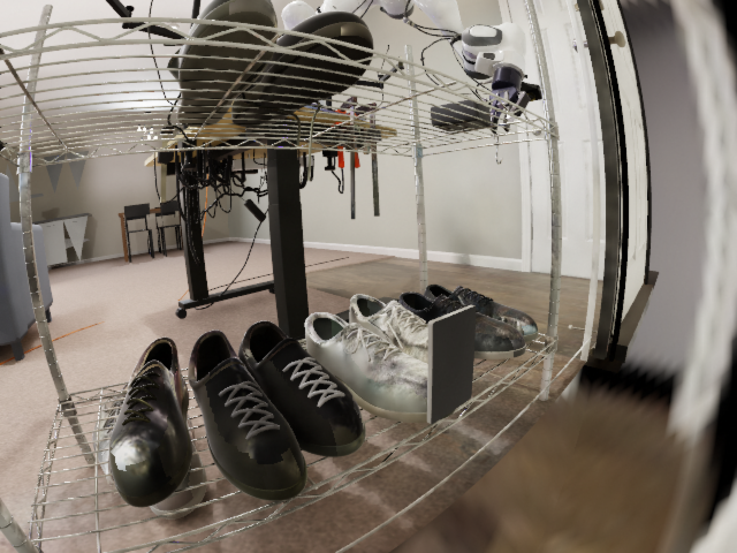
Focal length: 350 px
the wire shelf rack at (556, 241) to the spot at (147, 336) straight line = 1.426 m.
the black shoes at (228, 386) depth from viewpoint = 0.345 m.
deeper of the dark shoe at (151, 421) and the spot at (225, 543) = The spot at (225, 543).
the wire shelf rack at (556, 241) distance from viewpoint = 0.601 m.
